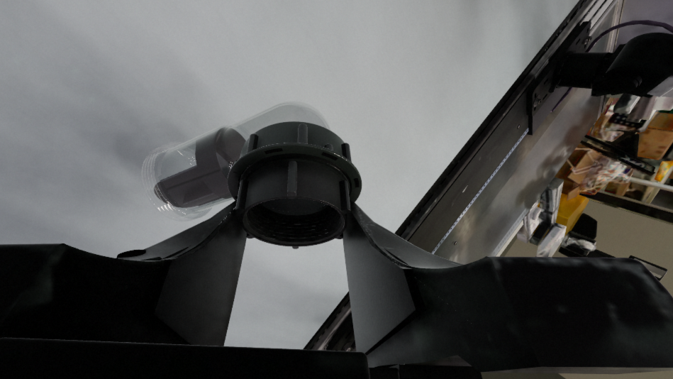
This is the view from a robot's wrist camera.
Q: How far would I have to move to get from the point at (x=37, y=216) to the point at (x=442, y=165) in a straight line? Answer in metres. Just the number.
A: 0.508
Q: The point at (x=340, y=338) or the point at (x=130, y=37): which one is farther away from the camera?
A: point at (x=340, y=338)
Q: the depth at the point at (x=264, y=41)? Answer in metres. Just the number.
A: 0.221
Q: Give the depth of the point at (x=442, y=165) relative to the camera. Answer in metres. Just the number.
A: 0.489
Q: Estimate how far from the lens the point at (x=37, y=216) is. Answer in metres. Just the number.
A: 0.161
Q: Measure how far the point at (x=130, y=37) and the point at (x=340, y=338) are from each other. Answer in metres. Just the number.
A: 0.493
